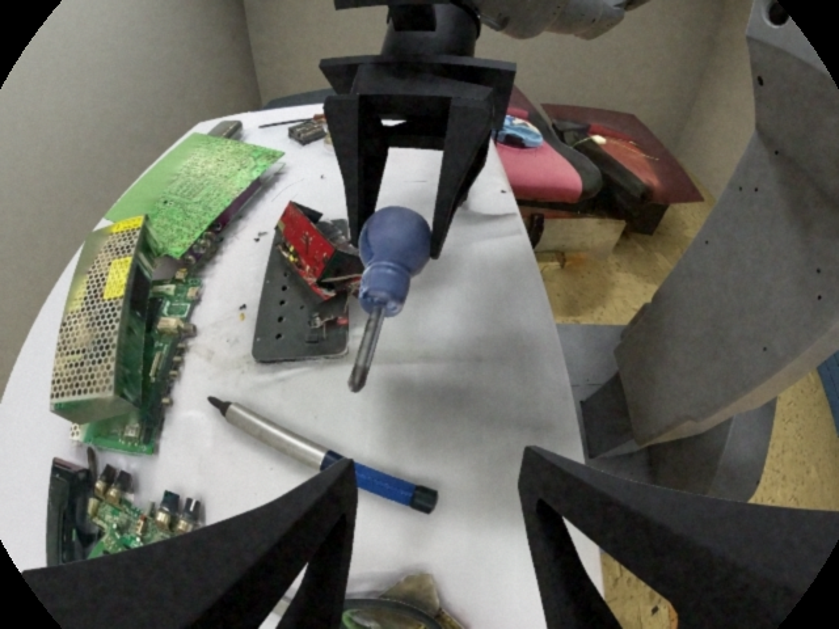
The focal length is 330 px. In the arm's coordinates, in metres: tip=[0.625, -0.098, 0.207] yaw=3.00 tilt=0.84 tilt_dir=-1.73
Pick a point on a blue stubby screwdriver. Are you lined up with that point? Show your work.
Blue stubby screwdriver: at (386, 277)
Where the gripper would land if it went straight down: (424, 500)
Offset right in the picture ~ -0.020 m
Offset up in the picture ~ 0.083 m
Picture right, in the arm's axes = (cos(yaw), sin(yaw)) = (cos(3.00), sin(3.00)) = (-0.990, 0.141)
Picture up, in the arm's axes = (-sin(yaw), cos(yaw)) = (-0.141, -0.990)
Move = offset right * picture right + offset up * picture up = -0.020 * (-0.990, 0.141) + 0.083 * (-0.141, -0.990) = (0.008, -0.085) m
New position = tip + move = (0.625, -0.098) + (0.008, -0.085) = (0.633, -0.183) m
Distance to move = sqrt(0.008**2 + (-0.085)**2) = 0.085 m
Lined up (within 0.02 m)? 0.085 >= 0.02, so no
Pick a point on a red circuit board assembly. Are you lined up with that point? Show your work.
Red circuit board assembly: at (338, 265)
Where the gripper would land if it went straight down: (424, 500)
Offset right in the picture ~ -0.069 m
Offset up in the picture ~ 0.171 m
Picture right, in the arm's axes = (cos(yaw), sin(yaw)) = (cos(3.00), sin(3.00)) = (-0.990, 0.141)
Picture up, in the arm's axes = (-sin(yaw), cos(yaw)) = (-0.141, -0.990)
Move = offset right * picture right + offset up * picture up = -0.069 * (-0.990, 0.141) + 0.171 * (-0.141, -0.990) = (0.044, -0.179) m
New position = tip + move = (0.625, -0.098) + (0.044, -0.179) = (0.669, -0.277) m
Distance to move = sqrt(0.044**2 + (-0.179)**2) = 0.184 m
Lined up (within 0.02 m)? 0.184 >= 0.02, so no
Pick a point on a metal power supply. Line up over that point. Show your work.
Metal power supply: at (119, 312)
Where the gripper would land if it went straight down: (424, 500)
Offset right in the picture ~ -0.234 m
Offset up in the picture ~ 0.093 m
Picture right, in the arm's axes = (cos(yaw), sin(yaw)) = (cos(3.00), sin(3.00)) = (-0.990, 0.141)
Picture up, in the arm's axes = (-sin(yaw), cos(yaw)) = (-0.141, -0.990)
Move = offset right * picture right + offset up * picture up = -0.234 * (-0.990, 0.141) + 0.093 * (-0.141, -0.990) = (0.219, -0.125) m
New position = tip + move = (0.625, -0.098) + (0.219, -0.125) = (0.844, -0.223) m
Distance to move = sqrt(0.219**2 + (-0.125)**2) = 0.252 m
Lined up to begin with (within 0.02 m)? 0.252 >= 0.02, so no
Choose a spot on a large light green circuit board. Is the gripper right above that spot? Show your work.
Large light green circuit board: at (185, 218)
Where the gripper would land if it went straight down: (424, 500)
Offset right in the picture ~ -0.266 m
Offset up in the picture ~ 0.246 m
Picture right, in the arm's axes = (cos(yaw), sin(yaw)) = (cos(3.00), sin(3.00)) = (-0.990, 0.141)
Picture up, in the arm's axes = (-sin(yaw), cos(yaw)) = (-0.141, -0.990)
Move = offset right * picture right + offset up * picture up = -0.266 * (-0.990, 0.141) + 0.246 * (-0.141, -0.990) = (0.229, -0.281) m
New position = tip + move = (0.625, -0.098) + (0.229, -0.281) = (0.854, -0.379) m
Distance to move = sqrt(0.229**2 + (-0.281)**2) = 0.362 m
Lined up (within 0.02 m)? 0.362 >= 0.02, so no
